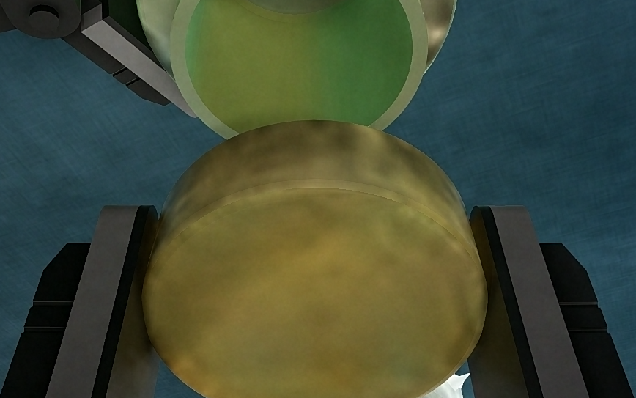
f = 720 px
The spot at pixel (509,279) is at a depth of 9.1 cm.
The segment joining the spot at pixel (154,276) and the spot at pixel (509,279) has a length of 4.5 cm.
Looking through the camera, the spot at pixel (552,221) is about 33.4 cm away.
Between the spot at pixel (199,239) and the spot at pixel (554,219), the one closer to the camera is the spot at pixel (199,239).
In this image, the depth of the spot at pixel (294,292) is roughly 9.3 cm.
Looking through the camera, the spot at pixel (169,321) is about 9.7 cm away.
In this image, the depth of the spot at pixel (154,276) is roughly 9.1 cm.
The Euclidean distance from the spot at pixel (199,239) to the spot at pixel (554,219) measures 27.5 cm.
